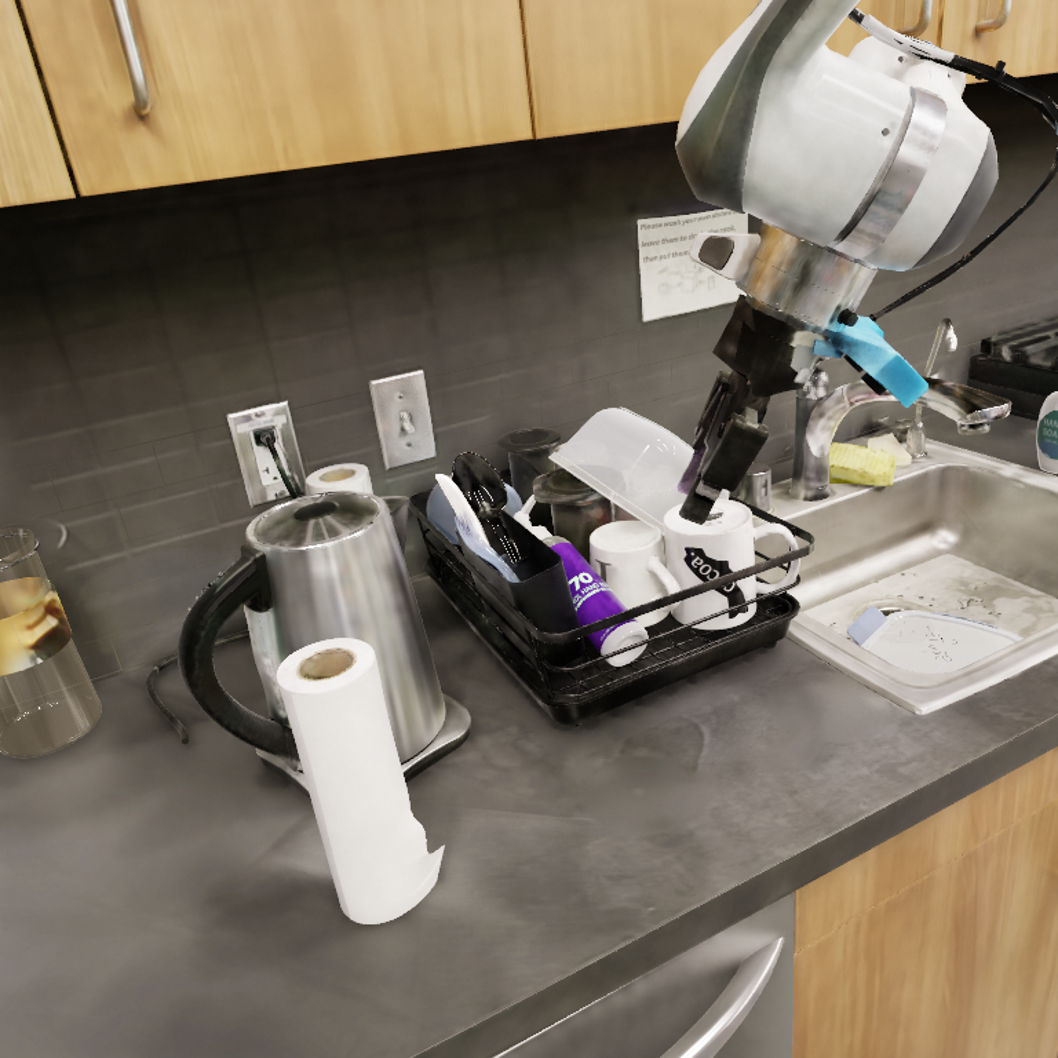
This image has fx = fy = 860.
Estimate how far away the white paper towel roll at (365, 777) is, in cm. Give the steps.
Physical span: about 6.3 cm
Edges: (310, 793), (400, 768)
Span in the image = sqrt((400 - 310)^2 + (793 - 768)^2) = 93 px
Distance = focal length * physical span / span in the image = 860 * 6.3 / 93 = 58.3 cm
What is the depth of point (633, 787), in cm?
73.0
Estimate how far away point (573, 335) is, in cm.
110.9
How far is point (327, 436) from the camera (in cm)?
100.6
